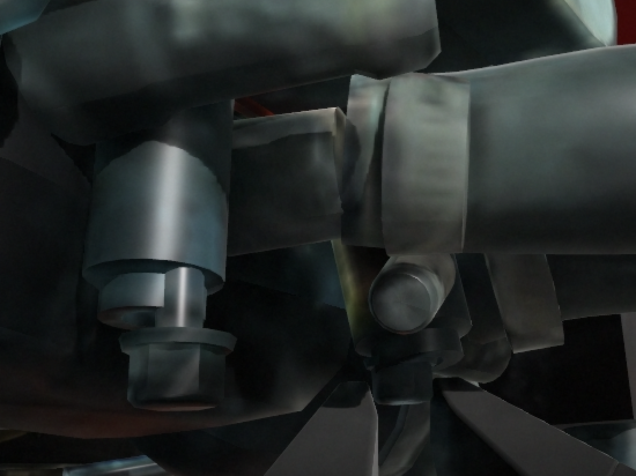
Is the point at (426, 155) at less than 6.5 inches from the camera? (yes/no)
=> yes
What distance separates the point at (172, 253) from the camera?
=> approx. 2.6 inches
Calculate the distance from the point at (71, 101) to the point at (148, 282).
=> approx. 0.7 inches
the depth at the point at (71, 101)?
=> approx. 2.6 inches
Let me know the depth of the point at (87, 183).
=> approx. 2.8 inches
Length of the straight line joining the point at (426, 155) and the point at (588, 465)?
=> approx. 1.4 inches
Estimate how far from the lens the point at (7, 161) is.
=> approx. 2.5 inches
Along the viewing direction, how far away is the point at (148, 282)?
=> approx. 2.6 inches
